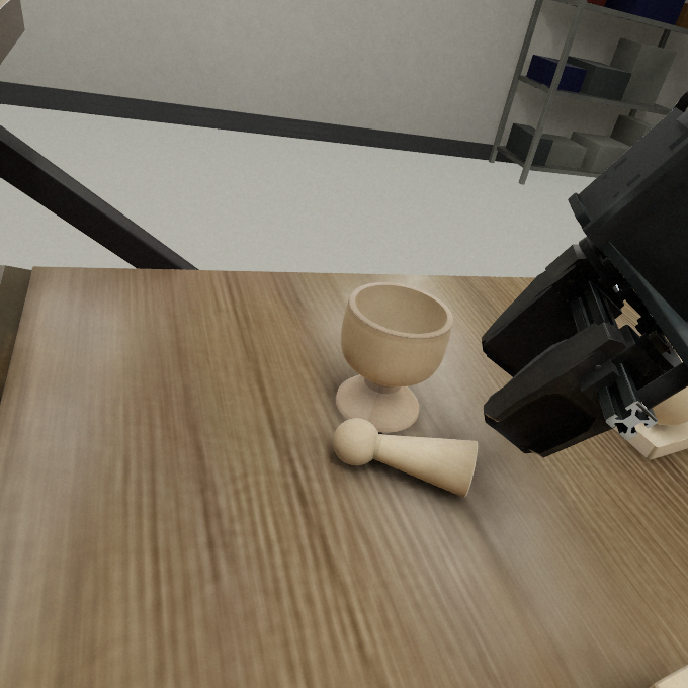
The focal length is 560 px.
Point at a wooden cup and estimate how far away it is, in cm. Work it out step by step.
Location: (377, 336)
Endpoints: (341, 345), (437, 369)
Size in pixels = sqrt((437 - 341)^2 + (369 - 345)^2) = 99 px
Actual size ≈ 4.4 cm
Distance = focal length * actual size / size in pixels = 560 * 4.4 / 99 = 24.9 cm
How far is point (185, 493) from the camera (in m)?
0.216
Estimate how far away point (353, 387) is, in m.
0.273
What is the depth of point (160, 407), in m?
0.251
